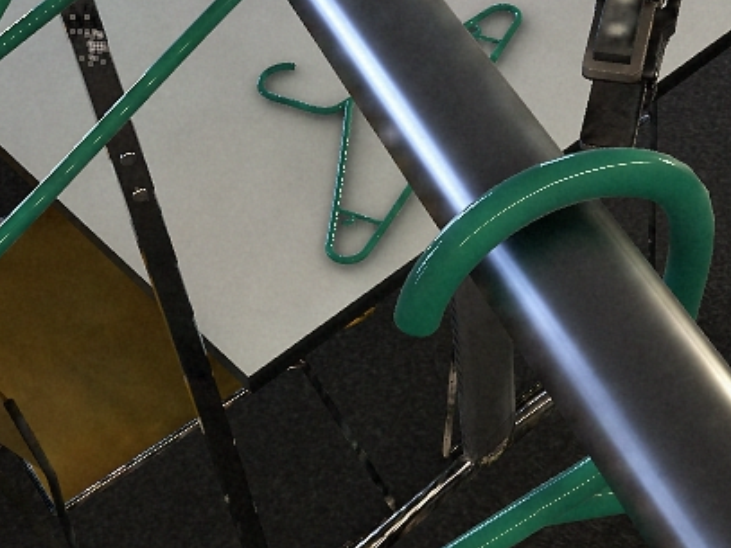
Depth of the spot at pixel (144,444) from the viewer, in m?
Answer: approximately 1.66 m
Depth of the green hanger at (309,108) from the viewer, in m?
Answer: approximately 1.53 m
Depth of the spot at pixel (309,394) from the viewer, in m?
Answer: approximately 2.20 m
